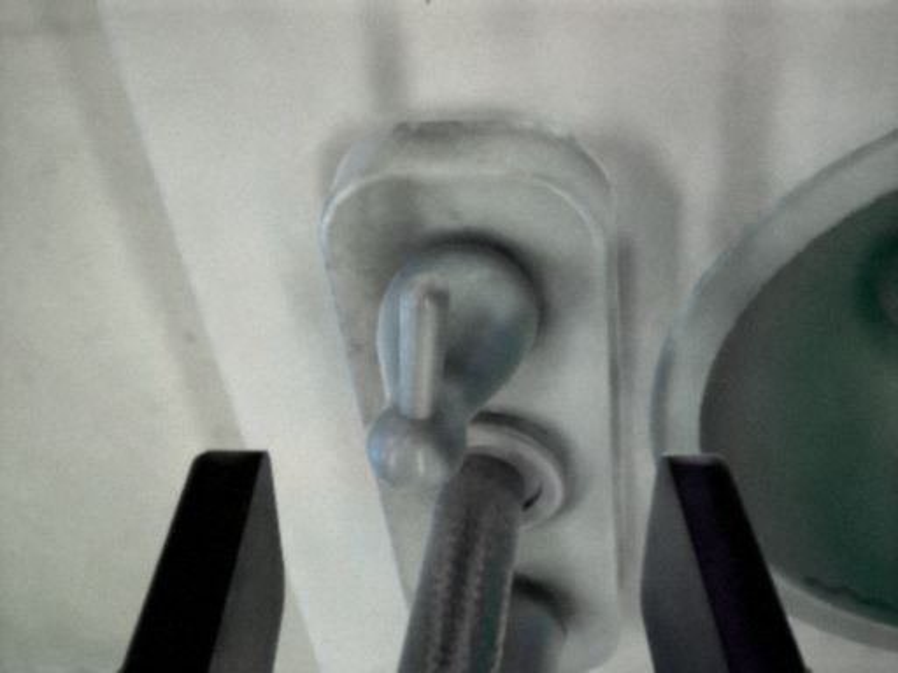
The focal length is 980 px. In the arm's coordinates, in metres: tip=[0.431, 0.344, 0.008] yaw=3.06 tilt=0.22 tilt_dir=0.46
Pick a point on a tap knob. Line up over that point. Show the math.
Tap knob: at (455, 326)
Spot straight below the gripper: (557, 99)
Gap right in the picture ≈ -0.012 m
Gap up in the picture ≈ -0.024 m
Picture right, in the arm's axes = (cos(yaw), sin(yaw)) = (cos(3.06), sin(3.06)) = (-0.997, 0.082)
Picture up, in the arm's axes = (-sin(yaw), cos(yaw)) = (-0.082, -0.997)
Move = gap right * picture right + gap up * picture up = -0.012 * (-0.997, 0.082) + (-0.024) * (-0.082, -0.997) = (0.014, 0.023) m
Goal = tip + move = (0.431, 0.344) + (0.014, 0.023) = (0.445, 0.367) m
Length of the move = sqrt(0.014^2 + 0.023^2) = 0.027 m
Lined up already (within 0.02 m)? 0.027 >= 0.02, so no
